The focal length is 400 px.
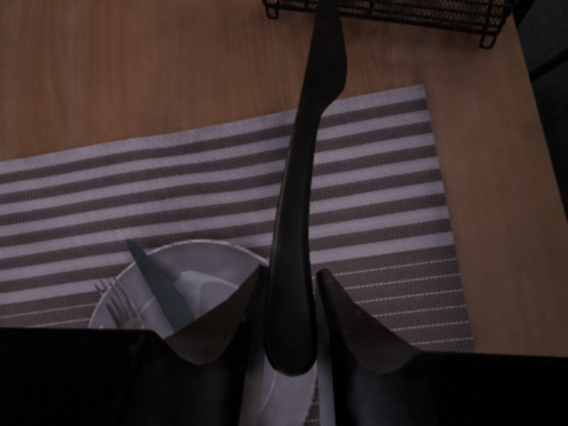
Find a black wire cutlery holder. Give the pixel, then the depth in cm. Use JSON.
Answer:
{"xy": [426, 24], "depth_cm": 32.9}

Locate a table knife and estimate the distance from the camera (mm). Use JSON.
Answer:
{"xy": [288, 351], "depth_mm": 121}

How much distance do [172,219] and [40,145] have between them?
0.18 m

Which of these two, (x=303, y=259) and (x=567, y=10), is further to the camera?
(x=567, y=10)

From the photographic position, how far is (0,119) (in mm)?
434

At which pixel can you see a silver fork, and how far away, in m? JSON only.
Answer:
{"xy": [135, 324], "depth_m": 0.351}

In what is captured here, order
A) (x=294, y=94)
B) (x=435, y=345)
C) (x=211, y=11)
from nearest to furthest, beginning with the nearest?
(x=435, y=345)
(x=294, y=94)
(x=211, y=11)

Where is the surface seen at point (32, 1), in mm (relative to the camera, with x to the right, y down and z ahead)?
(-293, -246, 461)

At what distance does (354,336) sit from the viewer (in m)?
0.08

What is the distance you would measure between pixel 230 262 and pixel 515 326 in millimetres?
239

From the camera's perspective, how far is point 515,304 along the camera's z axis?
1.046 ft

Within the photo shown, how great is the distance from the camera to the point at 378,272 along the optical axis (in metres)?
0.34

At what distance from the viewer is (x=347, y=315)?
9.7 centimetres

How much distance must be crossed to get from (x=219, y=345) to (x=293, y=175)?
0.09 metres

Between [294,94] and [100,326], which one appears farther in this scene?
[294,94]

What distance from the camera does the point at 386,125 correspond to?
1.188ft

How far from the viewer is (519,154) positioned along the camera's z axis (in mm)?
342

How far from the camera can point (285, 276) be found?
0.443 ft

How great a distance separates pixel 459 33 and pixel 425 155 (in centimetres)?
12.6

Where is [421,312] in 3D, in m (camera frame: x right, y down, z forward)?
(0.113, 0.082, 0.326)
